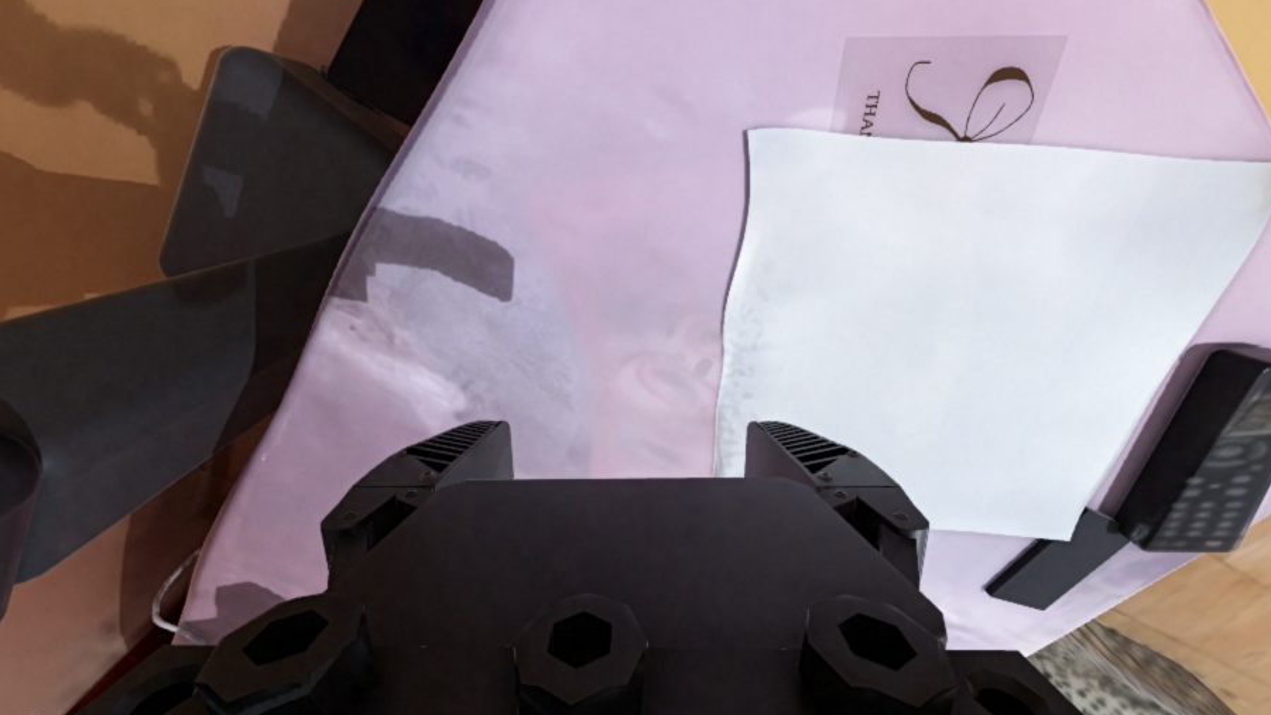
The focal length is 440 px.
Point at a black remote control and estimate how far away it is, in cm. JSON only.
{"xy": [1223, 454], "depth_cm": 35.0}
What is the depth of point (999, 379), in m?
0.354
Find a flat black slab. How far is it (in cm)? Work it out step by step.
Position in the image: (1031, 580)
Edges: (1008, 601), (1113, 518)
Apparent size = sqrt((1113 - 1008)^2 + (601 - 518)^2) = 134 px
Physical size: about 12.9 cm
Distance from the camera = focal length * physical size / apparent size = 440 * 12.9 / 134 = 42.4 cm
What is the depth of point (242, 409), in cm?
50.5
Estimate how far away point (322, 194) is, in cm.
75.0
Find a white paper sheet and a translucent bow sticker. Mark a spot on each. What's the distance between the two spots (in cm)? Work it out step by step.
White paper sheet: at (910, 322), depth: about 33.1 cm
Translucent bow sticker: at (970, 103), depth: about 26.9 cm
Difference in the image plane: about 12.7 cm
Depth difference = 33.1 - 26.9 = 6.2 cm
Total distance = sqrt(difference in the image plane^2 + depth difference^2) = sqrt(12.7^2 + 6.2^2) = 14.1 cm
